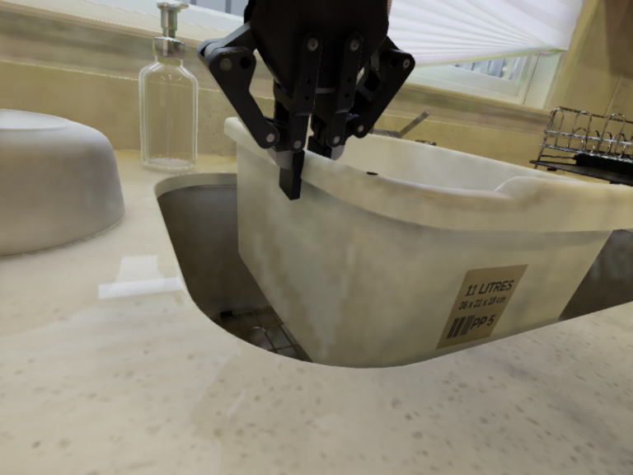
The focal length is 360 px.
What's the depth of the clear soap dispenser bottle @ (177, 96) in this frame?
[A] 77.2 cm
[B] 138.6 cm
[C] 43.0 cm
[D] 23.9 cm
C
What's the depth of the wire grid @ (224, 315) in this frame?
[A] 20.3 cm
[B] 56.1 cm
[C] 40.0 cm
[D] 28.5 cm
B
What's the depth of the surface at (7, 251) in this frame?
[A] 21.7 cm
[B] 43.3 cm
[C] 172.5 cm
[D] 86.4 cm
A
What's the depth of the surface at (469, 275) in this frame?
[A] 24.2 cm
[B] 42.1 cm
A
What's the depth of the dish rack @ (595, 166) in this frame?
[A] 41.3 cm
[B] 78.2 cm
B
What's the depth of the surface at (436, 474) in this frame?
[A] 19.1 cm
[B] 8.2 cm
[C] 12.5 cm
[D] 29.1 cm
C
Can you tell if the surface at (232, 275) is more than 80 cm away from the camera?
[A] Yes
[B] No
B
